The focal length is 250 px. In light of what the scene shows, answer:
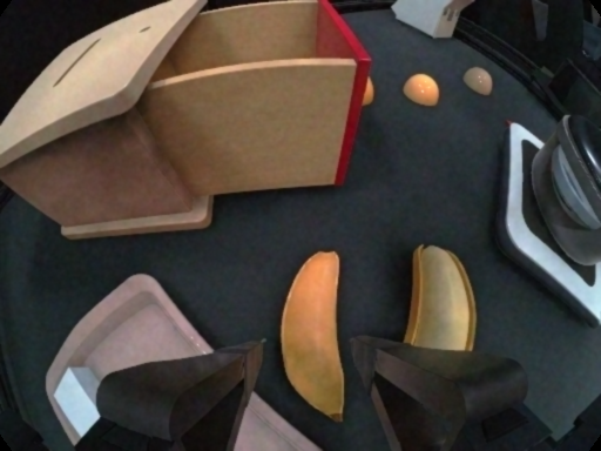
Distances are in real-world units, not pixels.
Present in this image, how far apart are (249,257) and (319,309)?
53 millimetres

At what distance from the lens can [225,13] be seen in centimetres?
12.7

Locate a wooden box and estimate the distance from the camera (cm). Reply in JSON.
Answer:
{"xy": [254, 100], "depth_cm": 9.6}

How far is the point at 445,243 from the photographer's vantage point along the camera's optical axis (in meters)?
0.156

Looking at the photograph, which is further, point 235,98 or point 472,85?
point 472,85

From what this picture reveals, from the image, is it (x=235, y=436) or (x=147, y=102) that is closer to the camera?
(x=235, y=436)

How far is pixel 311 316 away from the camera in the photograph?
0.444 feet

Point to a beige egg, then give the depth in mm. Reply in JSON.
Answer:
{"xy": [478, 79], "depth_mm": 231}

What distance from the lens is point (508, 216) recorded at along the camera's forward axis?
5.01 inches

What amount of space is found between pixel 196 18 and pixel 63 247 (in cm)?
21.7

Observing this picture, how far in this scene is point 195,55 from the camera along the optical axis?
0.154 metres

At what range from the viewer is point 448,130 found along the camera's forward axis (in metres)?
0.205

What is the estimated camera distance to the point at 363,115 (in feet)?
0.683

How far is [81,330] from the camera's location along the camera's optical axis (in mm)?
114

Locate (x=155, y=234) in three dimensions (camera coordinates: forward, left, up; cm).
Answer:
(15.9, 10.3, -0.6)

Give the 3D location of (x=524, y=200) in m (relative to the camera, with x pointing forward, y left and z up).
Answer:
(0.133, -0.164, 0.018)

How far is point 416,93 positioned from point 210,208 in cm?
22.2

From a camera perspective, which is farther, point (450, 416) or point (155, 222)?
point (155, 222)

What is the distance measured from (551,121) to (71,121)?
546 millimetres
